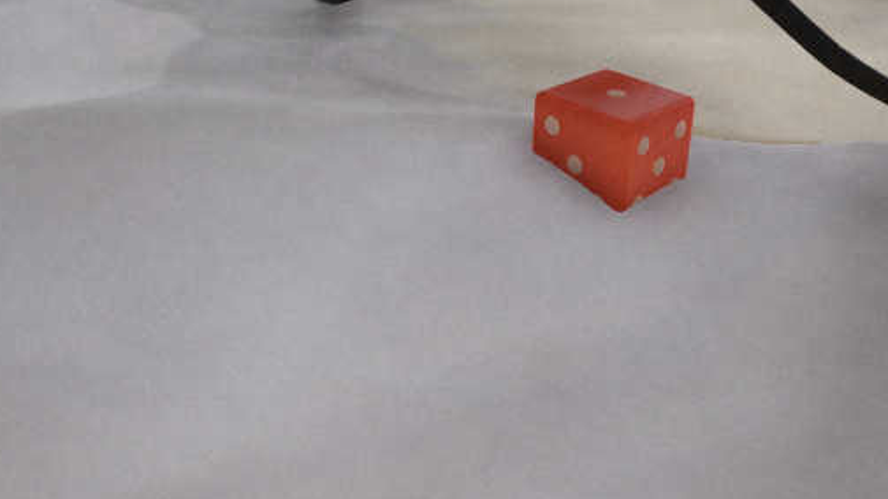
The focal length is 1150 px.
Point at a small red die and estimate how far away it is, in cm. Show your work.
Location: (644, 146)
Edges: (534, 114), (687, 164)
Span in pixels = √((687 - 534)² + (164 - 114)²) = 161 px
Actual span ≈ 2.2 cm
Distance = focal length · actual span / span in pixels = 1150 · 2.2 / 161 = 15.7 cm
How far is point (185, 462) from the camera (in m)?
0.107
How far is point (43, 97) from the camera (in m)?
0.184
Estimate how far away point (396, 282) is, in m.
0.134
